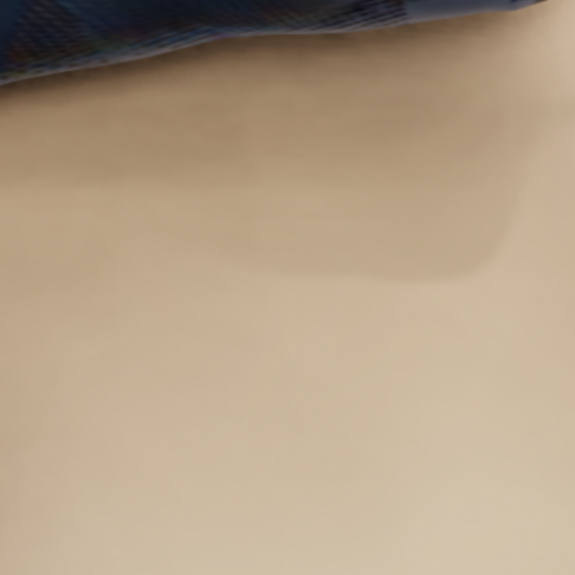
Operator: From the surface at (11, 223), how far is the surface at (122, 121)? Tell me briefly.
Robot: Approximately 2.5cm.
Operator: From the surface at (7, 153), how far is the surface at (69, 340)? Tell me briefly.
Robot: Approximately 3.2cm.
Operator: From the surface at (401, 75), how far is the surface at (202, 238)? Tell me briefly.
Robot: Approximately 4.6cm.
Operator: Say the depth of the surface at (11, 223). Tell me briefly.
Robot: It's about 20.8cm away.
